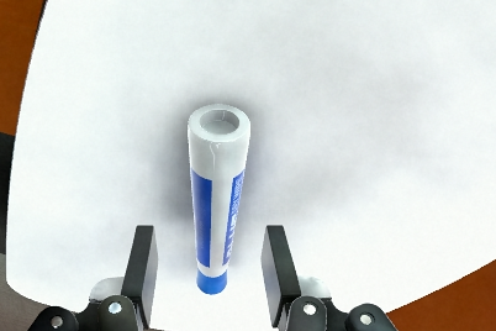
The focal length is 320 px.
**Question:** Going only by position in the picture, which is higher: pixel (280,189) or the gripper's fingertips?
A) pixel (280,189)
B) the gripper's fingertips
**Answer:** A

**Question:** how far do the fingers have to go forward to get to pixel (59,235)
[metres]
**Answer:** 0.018 m

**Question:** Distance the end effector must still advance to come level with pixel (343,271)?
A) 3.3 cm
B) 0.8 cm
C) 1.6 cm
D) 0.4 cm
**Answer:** A

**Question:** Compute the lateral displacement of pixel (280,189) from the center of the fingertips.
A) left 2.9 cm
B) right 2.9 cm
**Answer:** B

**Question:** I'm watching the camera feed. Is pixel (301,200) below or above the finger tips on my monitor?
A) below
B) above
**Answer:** B

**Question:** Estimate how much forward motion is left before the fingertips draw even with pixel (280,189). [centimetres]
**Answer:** 0.8 cm

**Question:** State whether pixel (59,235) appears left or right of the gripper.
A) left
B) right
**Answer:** A

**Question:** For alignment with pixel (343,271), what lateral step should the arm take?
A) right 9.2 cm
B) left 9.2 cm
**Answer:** A

